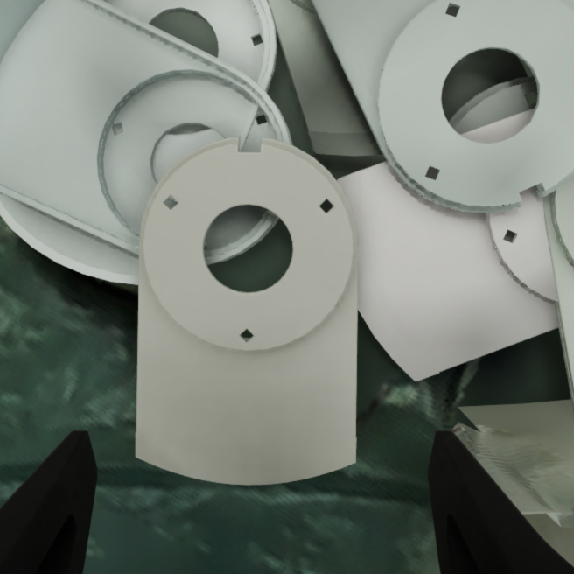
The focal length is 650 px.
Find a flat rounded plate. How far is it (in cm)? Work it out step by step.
Position in the image: (306, 378)
Endpoints: (245, 484), (249, 152)
Span in pixels = √((249 - 245)² + (484 - 152)²) = 332 px
Physical span ≈ 8.6 cm
Distance = focal length · physical span / span in pixels = 650 · 8.6 / 332 = 16.8 cm
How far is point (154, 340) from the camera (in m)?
0.16
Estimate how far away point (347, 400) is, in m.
0.17
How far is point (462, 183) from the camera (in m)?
0.15
